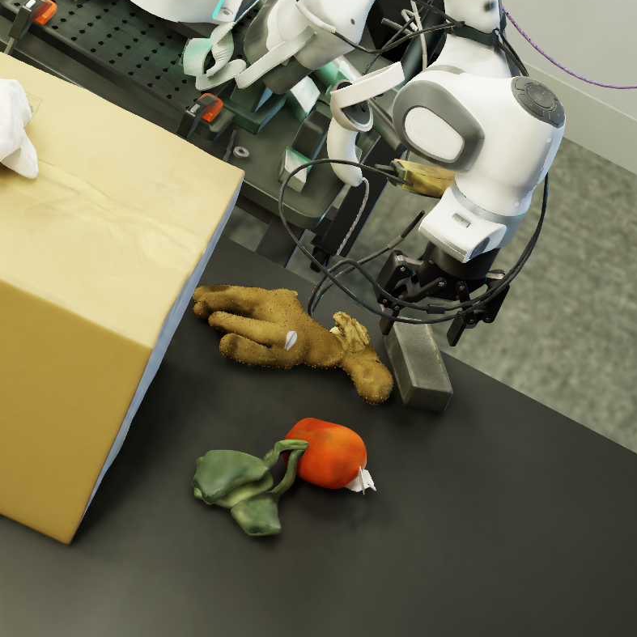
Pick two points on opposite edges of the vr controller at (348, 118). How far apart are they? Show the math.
Real size ≈ 11.4 cm
Endpoints: (328, 155), (375, 71)
Size in pixels = √((375 − 328)² + (155 − 71)²) = 96 px
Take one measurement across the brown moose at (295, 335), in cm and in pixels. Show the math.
Real size ≈ 21.8 cm
Endpoints: (195, 304), (383, 363)
Size in pixels = √((383 − 195)² + (363 − 304)²) = 197 px
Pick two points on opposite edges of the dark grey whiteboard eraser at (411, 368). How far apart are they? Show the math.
Real size ≈ 5.7 cm
Endpoints: (394, 374), (441, 359)
Size in pixels = √((441 − 394)² + (374 − 359)²) = 49 px
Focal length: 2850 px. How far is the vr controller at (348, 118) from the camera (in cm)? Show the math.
Depth = focal length × real size ÷ size in pixels = 2850 × 11.4 ÷ 96 = 338.4 cm
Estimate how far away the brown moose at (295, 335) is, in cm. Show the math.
Depth = focal length × real size ÷ size in pixels = 2850 × 21.8 ÷ 197 = 315.4 cm
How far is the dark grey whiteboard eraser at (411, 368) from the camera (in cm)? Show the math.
Depth = focal length × real size ÷ size in pixels = 2850 × 5.7 ÷ 49 = 331.5 cm
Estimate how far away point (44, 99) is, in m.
2.886
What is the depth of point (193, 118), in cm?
327.0
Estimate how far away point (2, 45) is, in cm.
332.3
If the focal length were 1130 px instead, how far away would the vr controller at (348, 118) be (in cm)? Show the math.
Depth = focal length × real size ÷ size in pixels = 1130 × 11.4 ÷ 96 = 134.2 cm
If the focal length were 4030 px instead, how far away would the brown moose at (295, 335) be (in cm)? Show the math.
Depth = focal length × real size ÷ size in pixels = 4030 × 21.8 ÷ 197 = 446.0 cm
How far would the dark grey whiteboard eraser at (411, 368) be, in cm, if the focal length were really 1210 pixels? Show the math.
Depth = focal length × real size ÷ size in pixels = 1210 × 5.7 ÷ 49 = 140.8 cm
